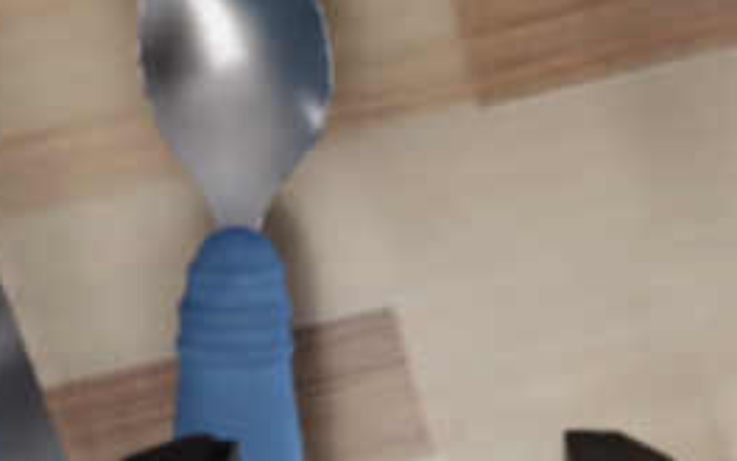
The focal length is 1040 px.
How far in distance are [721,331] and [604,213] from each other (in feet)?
0.097

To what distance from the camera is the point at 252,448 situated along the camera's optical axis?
0.173 m

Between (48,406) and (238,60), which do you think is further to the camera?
(48,406)

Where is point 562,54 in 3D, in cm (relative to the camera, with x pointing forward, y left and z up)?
(16.5, -3.2, 2.9)

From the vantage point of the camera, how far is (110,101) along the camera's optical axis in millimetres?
177

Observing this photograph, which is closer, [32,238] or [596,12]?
[596,12]

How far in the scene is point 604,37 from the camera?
0.537ft

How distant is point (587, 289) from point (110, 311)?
83 mm

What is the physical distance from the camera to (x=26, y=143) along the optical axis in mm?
181

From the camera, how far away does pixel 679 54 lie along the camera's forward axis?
163 millimetres

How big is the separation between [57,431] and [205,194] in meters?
0.056

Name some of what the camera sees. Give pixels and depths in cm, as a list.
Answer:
- spoon (252, 121): 17.2 cm

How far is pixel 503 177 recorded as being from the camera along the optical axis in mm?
172

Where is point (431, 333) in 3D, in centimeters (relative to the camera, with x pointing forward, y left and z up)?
(18.2, -1.1, -1.8)

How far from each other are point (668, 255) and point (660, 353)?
0.70 inches

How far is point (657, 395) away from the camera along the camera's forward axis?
0.591ft

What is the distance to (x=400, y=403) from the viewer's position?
187 mm
